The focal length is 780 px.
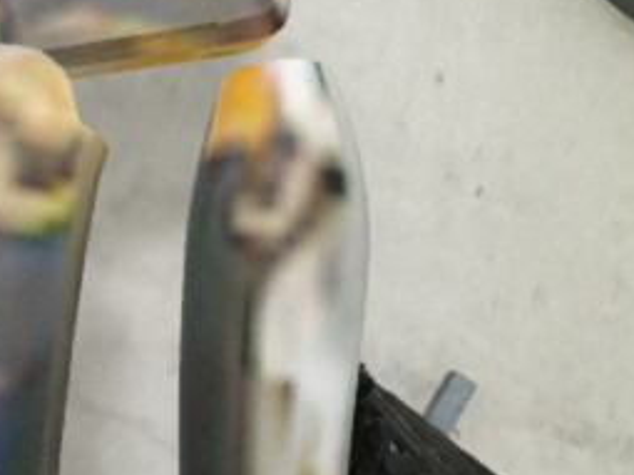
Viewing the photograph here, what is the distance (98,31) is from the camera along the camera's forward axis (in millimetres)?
89

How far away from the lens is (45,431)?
7.9cm

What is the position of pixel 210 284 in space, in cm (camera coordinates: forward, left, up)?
(8.6, 1.2, -0.5)

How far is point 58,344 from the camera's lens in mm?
79

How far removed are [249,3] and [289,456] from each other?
53mm

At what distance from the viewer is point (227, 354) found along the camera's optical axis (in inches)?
3.28

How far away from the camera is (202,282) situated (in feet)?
0.28

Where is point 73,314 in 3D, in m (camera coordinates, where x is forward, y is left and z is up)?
(0.082, 0.026, -0.008)

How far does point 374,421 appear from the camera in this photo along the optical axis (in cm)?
8.7

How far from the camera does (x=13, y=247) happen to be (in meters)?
0.07

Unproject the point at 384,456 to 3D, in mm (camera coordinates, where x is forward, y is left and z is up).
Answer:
(82, -6, -22)

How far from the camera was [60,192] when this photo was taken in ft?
0.25

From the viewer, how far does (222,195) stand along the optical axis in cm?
8.6
